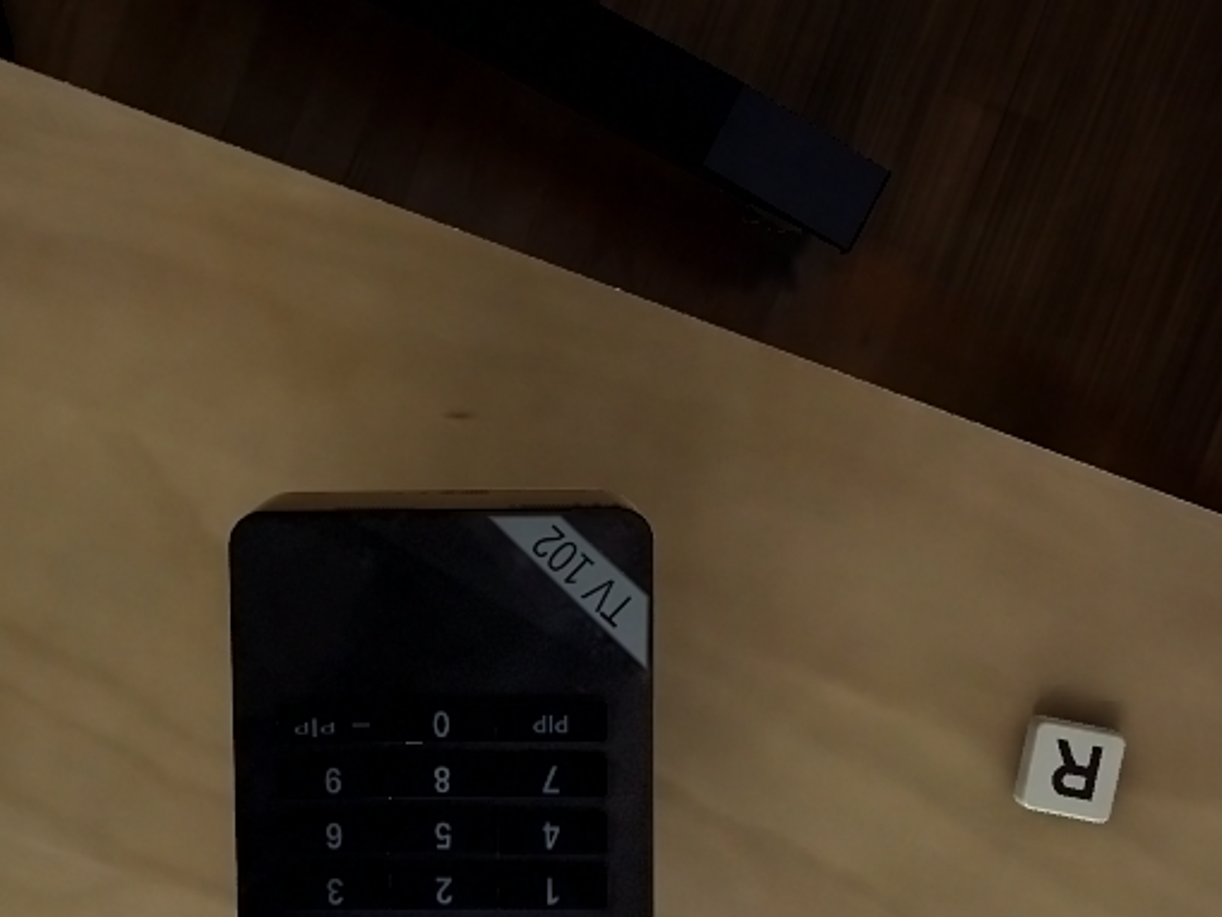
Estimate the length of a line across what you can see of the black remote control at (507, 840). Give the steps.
Actual span ≈ 5.4 cm
Edge pixels: (235, 843), (654, 839)
Span in pixels = √((654 − 235)² + (843 − 839)²) = 419 px
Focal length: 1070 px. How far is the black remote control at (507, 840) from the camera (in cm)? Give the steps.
Depth = focal length × actual span / span in pixels = 1070 × 5.4 / 419 = 13.8 cm
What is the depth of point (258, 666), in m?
0.136
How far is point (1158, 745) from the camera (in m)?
0.223
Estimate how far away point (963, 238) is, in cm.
96.6
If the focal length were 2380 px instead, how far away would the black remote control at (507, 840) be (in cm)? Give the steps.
Depth = focal length × actual span / span in pixels = 2380 × 5.4 / 419 = 30.7 cm
